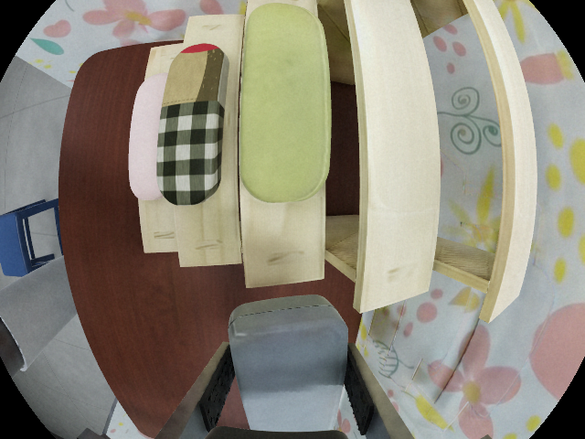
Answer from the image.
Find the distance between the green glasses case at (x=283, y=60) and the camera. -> Roughly 116 millimetres
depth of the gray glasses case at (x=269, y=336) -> Roughly 88 millimetres
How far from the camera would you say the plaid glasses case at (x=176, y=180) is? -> Roughly 169 millimetres
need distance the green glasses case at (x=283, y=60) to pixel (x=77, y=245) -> Roughly 426 millimetres
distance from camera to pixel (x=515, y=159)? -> Roughly 76 millimetres
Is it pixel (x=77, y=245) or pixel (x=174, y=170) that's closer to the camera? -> Pixel (x=174, y=170)
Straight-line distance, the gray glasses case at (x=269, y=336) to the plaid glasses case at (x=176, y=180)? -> Roughly 146 millimetres
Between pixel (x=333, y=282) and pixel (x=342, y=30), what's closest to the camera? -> Pixel (x=342, y=30)
